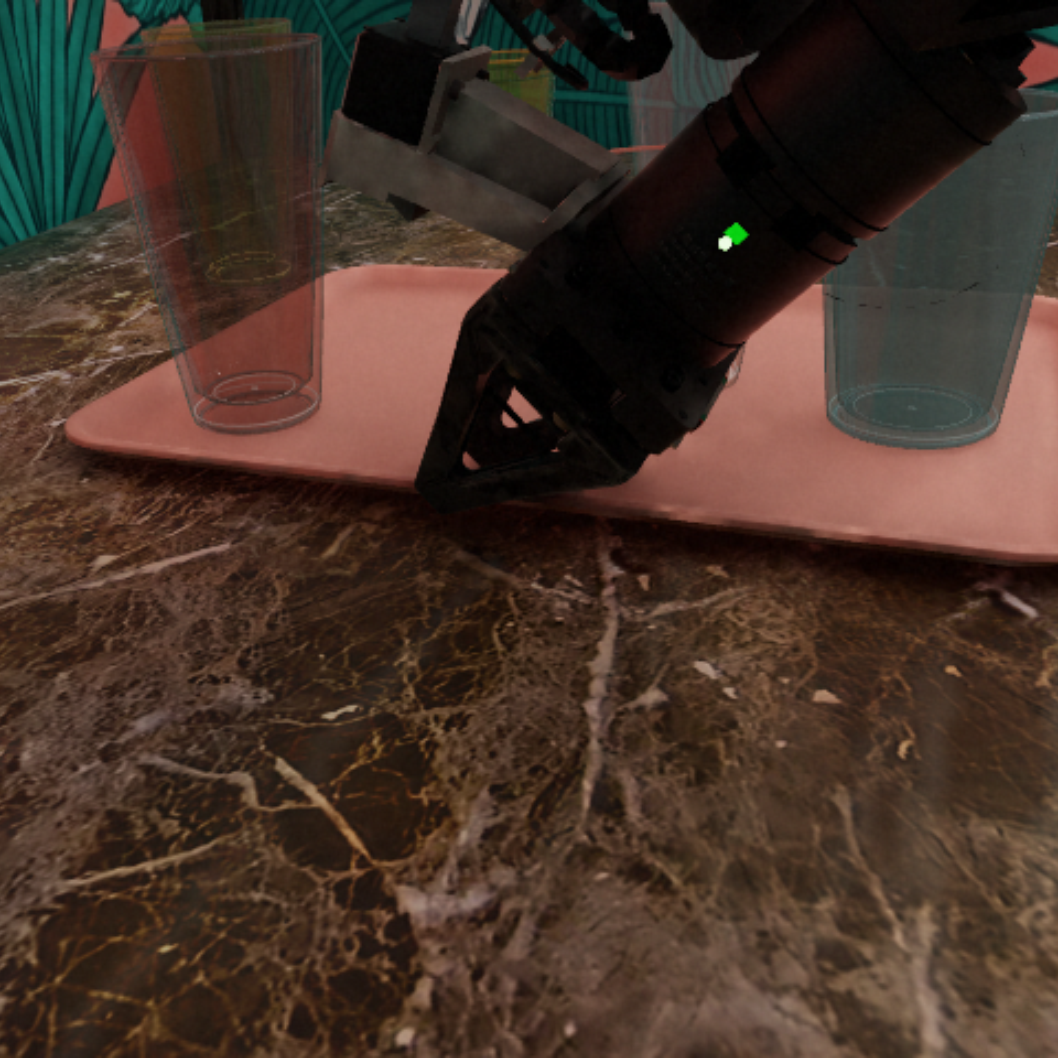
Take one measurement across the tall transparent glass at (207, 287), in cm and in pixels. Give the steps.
Physical span ≈ 15.5 cm
Endpoints: (207, 35), (207, 431)
Apparent span = 431 - 35 = 396 px
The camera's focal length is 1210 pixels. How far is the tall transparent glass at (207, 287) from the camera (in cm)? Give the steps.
Distance = focal length × physical span / apparent span = 1210 × 15.5 / 396 = 47.4 cm
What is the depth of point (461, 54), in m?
0.351
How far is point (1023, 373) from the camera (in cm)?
49.0
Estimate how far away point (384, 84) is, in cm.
35.2
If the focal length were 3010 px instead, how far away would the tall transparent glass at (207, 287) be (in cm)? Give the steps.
Distance = focal length × physical span / apparent span = 3010 × 15.5 / 396 = 117.8 cm
